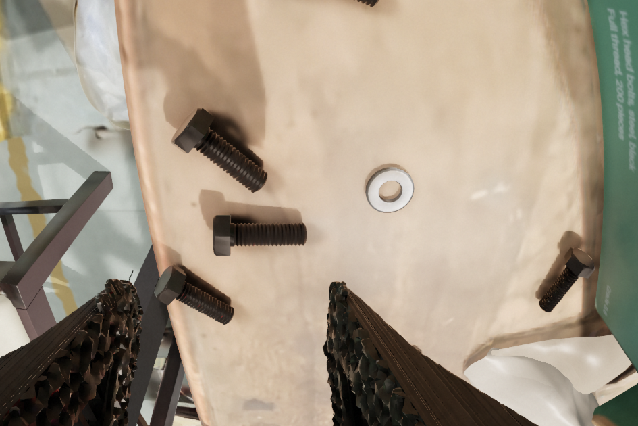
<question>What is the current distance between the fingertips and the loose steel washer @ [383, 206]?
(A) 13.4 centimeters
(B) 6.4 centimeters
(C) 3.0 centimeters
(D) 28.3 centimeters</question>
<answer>B</answer>
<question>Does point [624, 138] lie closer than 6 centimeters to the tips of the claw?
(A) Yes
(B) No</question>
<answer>B</answer>
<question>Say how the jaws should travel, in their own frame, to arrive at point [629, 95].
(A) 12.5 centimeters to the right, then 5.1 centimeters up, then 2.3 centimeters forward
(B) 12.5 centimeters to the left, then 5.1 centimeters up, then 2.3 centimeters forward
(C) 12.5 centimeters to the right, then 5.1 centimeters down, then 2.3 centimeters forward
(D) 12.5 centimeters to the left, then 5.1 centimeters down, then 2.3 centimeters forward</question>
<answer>A</answer>
